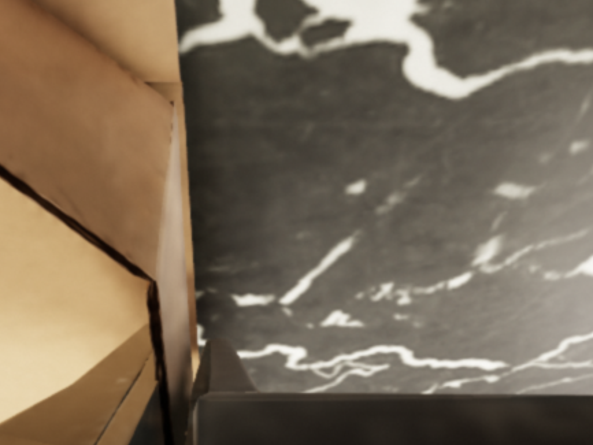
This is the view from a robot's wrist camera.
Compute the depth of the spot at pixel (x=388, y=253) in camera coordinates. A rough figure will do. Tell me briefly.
Around 13 centimetres.
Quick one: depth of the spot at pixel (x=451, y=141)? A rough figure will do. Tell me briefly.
Estimated at 12 centimetres.
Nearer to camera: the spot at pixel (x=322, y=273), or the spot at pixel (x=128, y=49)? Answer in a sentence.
The spot at pixel (x=128, y=49) sits closer.
